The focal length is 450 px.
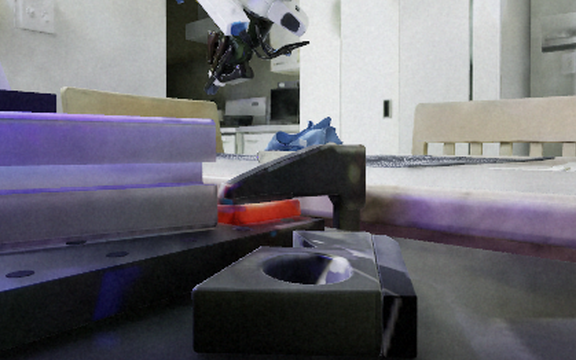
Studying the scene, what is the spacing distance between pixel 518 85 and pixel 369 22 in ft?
2.786

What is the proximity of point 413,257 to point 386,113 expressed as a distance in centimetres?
229.2

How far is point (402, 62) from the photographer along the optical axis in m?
2.313

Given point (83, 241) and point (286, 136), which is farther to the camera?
point (286, 136)

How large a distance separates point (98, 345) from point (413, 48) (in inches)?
93.70

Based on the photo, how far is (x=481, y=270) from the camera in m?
0.160

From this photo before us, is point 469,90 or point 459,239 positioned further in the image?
point 469,90

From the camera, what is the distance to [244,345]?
0.315 ft

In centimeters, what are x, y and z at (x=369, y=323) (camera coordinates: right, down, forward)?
(1.7, 2.9, 9.3)

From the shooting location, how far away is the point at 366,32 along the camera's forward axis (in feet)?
8.020

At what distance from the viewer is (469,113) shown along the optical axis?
40.62 inches

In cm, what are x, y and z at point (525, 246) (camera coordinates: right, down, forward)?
(12.9, 3.6, 24.4)

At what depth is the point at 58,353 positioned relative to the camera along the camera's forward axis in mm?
99

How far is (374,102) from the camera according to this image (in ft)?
8.006

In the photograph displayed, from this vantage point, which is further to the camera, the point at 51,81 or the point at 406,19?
the point at 406,19

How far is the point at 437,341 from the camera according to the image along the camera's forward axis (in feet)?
0.339

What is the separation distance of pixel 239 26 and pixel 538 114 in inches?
27.37
